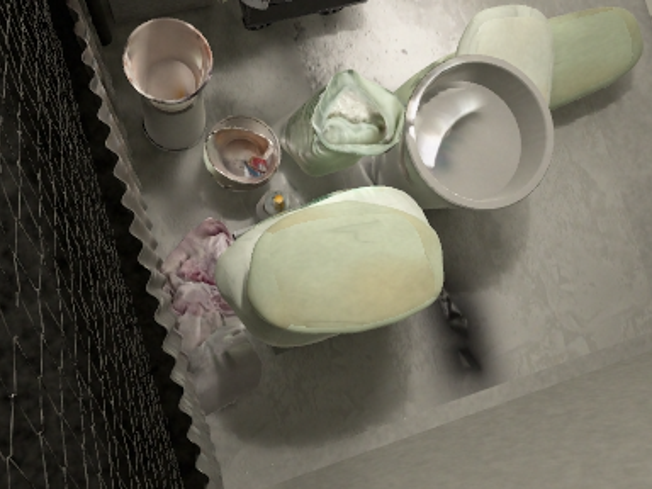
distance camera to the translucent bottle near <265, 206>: 217 cm
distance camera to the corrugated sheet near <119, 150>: 163 cm
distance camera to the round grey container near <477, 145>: 210 cm
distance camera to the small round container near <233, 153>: 224 cm
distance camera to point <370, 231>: 172 cm
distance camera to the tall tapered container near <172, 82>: 194 cm
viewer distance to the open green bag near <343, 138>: 200 cm
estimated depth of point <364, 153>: 202 cm
